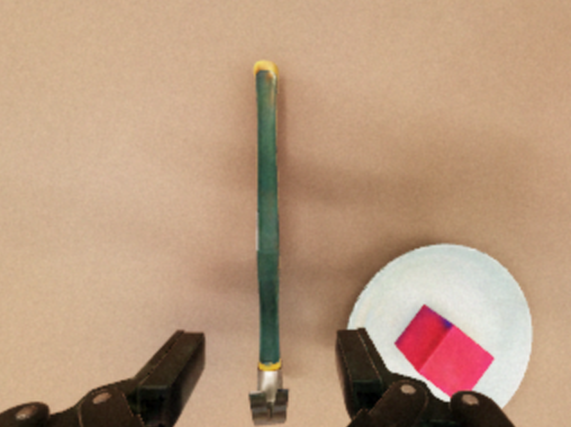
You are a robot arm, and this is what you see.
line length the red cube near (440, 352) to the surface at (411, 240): 9.9 cm
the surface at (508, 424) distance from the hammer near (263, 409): 14.5 cm
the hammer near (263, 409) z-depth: 18.8 cm
